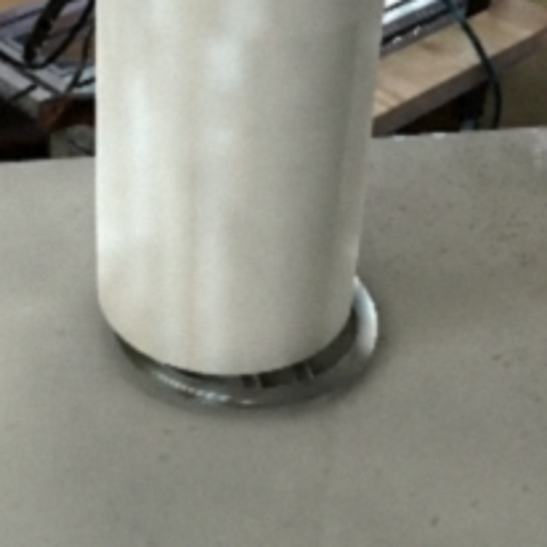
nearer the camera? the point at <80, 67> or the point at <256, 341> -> That would be the point at <256, 341>.
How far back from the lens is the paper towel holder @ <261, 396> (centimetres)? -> It's 60.5 cm away.
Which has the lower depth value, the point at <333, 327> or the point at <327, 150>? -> The point at <327, 150> sits closer.
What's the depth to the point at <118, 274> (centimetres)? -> Around 60.1 cm.
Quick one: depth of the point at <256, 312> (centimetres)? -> About 58.6 cm from the camera.
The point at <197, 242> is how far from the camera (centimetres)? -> 56.0 cm or so.
